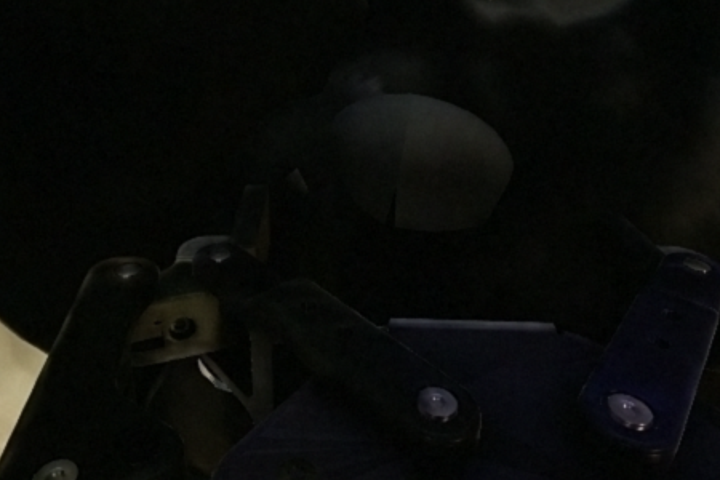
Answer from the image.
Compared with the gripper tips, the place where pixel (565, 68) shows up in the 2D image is higher.
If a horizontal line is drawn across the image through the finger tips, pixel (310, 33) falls above it.
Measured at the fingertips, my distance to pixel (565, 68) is 7.3cm.
